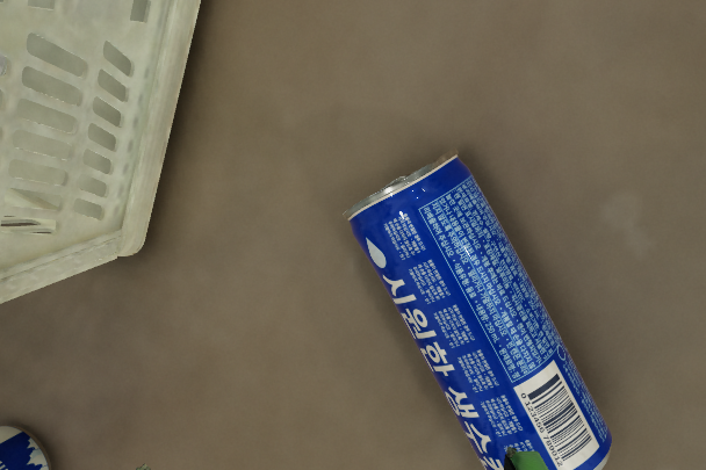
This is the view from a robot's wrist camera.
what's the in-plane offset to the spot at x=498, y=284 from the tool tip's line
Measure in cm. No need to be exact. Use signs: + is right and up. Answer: [+6, +2]
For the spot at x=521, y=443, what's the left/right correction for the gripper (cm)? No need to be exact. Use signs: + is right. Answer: +7
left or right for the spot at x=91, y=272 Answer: left
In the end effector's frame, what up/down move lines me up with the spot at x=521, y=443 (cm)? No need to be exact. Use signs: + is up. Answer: -3
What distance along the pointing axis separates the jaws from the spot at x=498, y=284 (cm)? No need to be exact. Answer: 7
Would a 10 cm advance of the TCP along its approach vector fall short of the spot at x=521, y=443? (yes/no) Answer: no
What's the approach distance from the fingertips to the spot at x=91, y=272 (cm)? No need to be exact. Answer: 19
